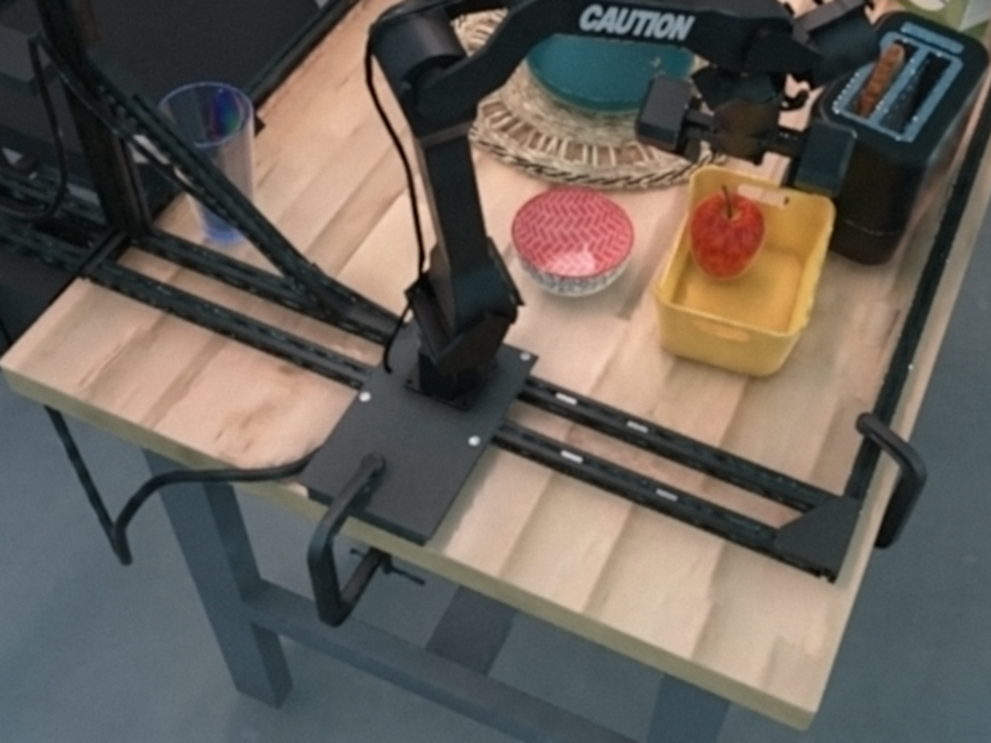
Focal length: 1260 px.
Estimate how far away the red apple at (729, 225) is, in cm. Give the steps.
Physical span ≈ 8.5 cm
Edge pixels: (704, 272), (745, 196)
Span in pixels = sqrt((745 - 704)^2 + (272 - 196)^2) = 86 px
Distance = focal length * physical span / span in pixels = 1260 * 8.5 / 86 = 124.5 cm
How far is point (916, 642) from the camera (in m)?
1.918
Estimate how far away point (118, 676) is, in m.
1.781
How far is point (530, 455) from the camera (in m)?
1.117
